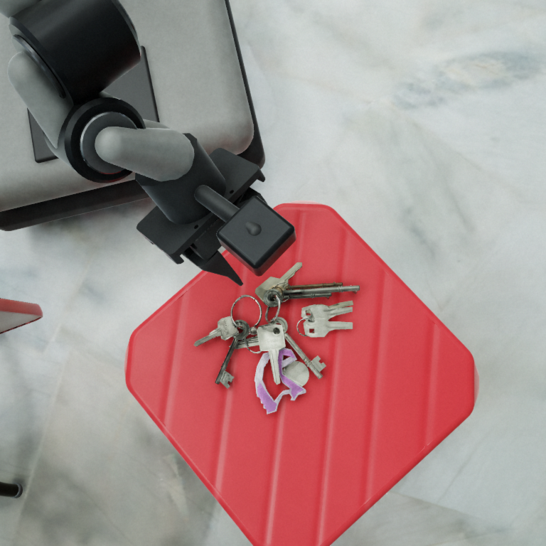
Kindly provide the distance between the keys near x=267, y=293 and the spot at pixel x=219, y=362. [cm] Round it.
8

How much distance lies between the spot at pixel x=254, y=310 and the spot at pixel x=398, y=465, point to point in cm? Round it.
20

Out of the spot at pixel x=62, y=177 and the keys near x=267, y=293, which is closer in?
keys near x=267, y=293

